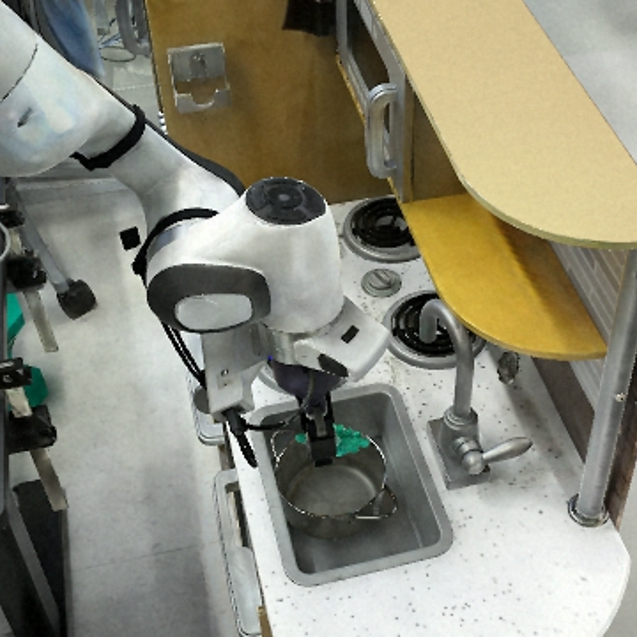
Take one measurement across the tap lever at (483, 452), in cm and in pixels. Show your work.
Physical size ≈ 7.0 cm
Edges: (462, 462), (520, 437)
Apparent size = √((520 − 462)² + (462 − 437)²) = 63 px
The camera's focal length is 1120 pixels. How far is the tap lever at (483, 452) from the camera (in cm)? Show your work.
Depth = focal length × physical size ÷ apparent size = 1120 × 7.0 ÷ 63 = 124.4 cm
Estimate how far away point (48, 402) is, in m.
2.095
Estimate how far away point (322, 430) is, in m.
1.127
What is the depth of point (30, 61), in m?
0.843
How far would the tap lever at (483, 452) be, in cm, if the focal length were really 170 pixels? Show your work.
Depth = focal length × physical size ÷ apparent size = 170 × 7.0 ÷ 63 = 18.9 cm
